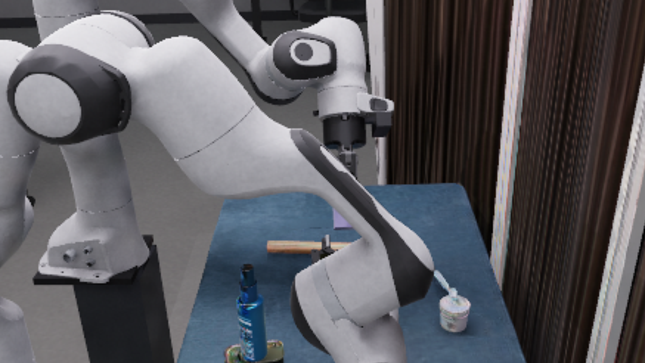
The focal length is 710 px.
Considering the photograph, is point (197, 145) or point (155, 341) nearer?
point (197, 145)

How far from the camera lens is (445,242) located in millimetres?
1549

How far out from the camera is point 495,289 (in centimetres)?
138.7

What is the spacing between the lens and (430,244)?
1.54m

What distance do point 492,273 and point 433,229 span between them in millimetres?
204

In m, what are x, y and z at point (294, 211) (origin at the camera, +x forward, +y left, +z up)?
(1.694, 0.066, -0.072)

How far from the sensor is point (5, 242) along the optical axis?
3.051 ft

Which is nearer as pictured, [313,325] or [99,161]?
[313,325]

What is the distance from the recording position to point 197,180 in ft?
2.58

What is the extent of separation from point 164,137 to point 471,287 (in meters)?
0.82

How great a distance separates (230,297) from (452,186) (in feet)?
2.21

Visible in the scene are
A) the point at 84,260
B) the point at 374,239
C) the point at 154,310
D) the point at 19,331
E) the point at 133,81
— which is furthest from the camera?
the point at 154,310

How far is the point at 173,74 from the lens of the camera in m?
0.73

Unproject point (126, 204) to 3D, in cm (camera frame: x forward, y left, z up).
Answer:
(143.7, 39.5, -4.6)

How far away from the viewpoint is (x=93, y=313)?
1500mm

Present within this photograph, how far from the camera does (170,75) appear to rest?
2.408 ft

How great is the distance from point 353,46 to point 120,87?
0.59 metres
